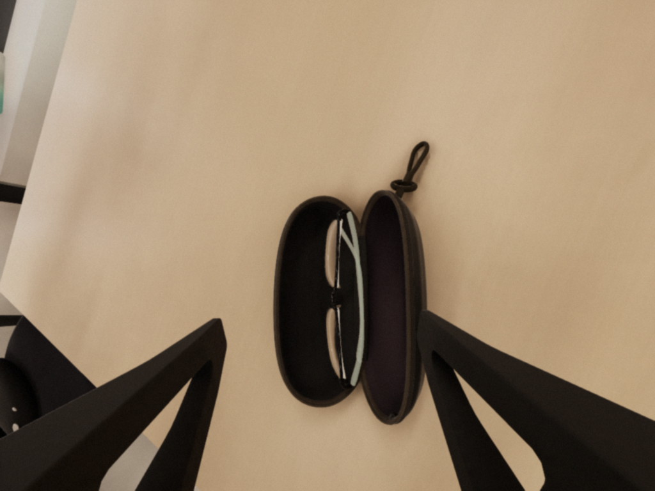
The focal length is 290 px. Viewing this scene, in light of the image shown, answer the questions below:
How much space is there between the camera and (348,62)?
0.275 m

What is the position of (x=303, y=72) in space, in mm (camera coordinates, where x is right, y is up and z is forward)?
(-24, 174, 294)

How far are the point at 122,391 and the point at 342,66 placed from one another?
29.9cm

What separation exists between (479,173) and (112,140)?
0.468 m

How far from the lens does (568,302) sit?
199 mm

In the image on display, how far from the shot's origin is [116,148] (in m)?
0.407

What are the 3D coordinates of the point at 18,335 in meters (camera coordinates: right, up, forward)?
(-1.098, -0.319, 1.041)

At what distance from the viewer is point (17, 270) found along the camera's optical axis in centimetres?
49.4

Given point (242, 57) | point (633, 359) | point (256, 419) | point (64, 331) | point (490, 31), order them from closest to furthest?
point (633, 359)
point (490, 31)
point (256, 419)
point (242, 57)
point (64, 331)

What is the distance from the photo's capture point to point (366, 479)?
0.245 m

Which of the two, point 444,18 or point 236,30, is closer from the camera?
point 444,18

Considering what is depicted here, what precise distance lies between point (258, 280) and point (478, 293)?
201 mm

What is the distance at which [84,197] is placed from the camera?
1.410 feet

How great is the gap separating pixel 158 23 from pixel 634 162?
52.4 centimetres

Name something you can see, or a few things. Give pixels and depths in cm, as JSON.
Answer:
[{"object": "folded glasses", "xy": [332, 262], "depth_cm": 23.2}]

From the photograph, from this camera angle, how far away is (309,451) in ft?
0.873

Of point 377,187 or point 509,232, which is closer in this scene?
point 509,232

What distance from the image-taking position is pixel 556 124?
0.208 m
